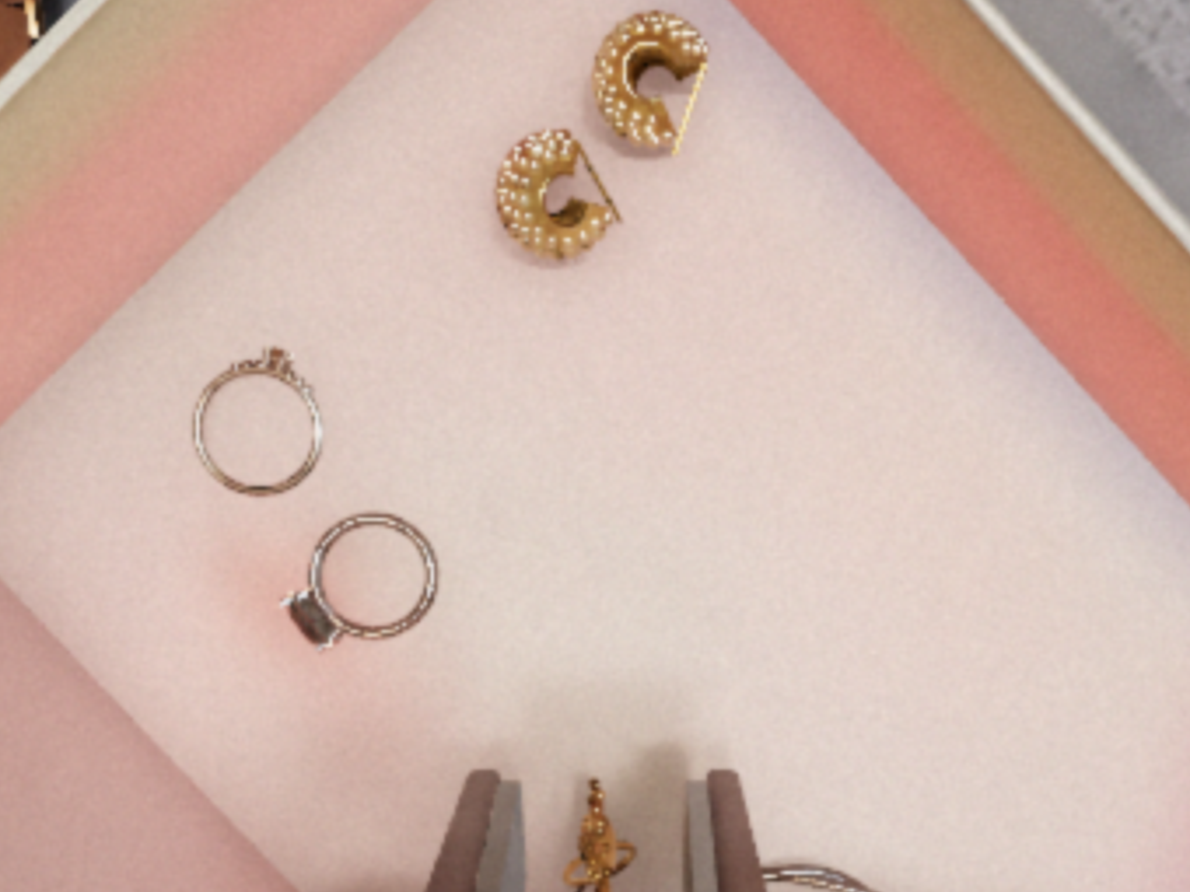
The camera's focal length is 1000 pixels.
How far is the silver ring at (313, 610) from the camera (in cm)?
15.3
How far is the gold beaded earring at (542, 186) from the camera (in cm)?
14.2
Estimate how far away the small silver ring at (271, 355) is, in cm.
15.2
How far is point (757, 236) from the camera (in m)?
0.156
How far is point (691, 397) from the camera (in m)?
0.158
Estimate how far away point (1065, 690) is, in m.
0.160
